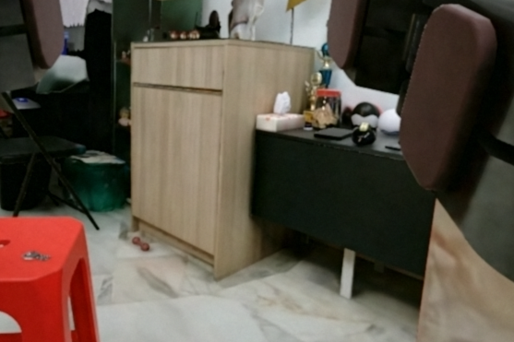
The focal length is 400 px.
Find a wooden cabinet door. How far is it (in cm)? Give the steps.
Pixel: (186, 206)
Endpoints: (170, 233), (177, 88)
Apparent span = sqrt((177 - 170)^2 + (233 - 88)^2) = 145 px
True span ≈ 61.6 cm
Distance from the camera = focal length * true span / apparent span = 400 * 61.6 / 145 = 169.9 cm
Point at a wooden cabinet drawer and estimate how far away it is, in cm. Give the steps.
Pixel: (182, 69)
Endpoints: (177, 85), (178, 47)
Apparent span = sqrt((178 - 177)^2 + (85 - 47)^2) = 38 px
True span ≈ 15.3 cm
Distance from the camera = focal length * true span / apparent span = 400 * 15.3 / 38 = 161.1 cm
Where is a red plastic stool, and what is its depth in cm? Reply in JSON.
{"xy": [5, 291], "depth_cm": 65.4}
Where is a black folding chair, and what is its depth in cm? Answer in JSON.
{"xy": [51, 143], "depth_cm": 190.6}
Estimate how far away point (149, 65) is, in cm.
173.1
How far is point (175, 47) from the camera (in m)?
1.602
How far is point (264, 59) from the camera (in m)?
1.553
